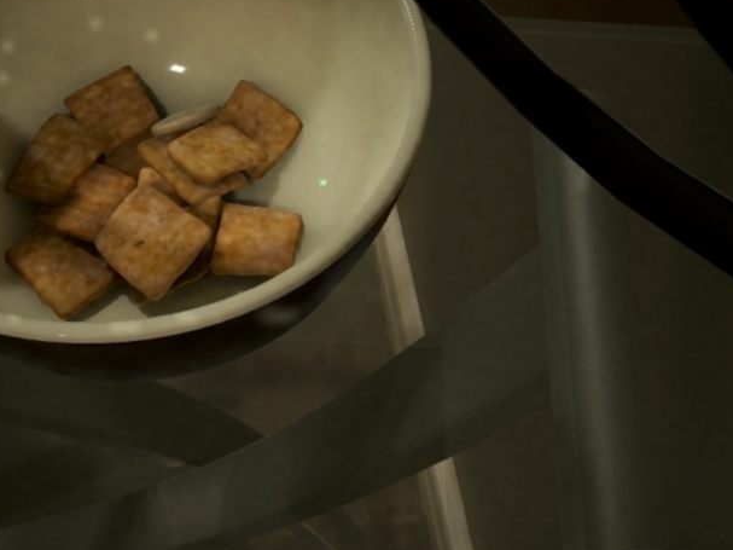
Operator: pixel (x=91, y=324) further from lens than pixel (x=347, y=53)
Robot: No
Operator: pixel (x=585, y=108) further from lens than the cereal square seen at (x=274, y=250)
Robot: No
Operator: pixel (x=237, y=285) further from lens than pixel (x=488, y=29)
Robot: Yes
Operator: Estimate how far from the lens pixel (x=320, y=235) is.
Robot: Approx. 8.3 inches
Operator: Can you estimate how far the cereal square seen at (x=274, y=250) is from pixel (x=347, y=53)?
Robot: Approx. 1.8 inches
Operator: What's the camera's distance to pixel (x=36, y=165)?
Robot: Approx. 8.5 inches
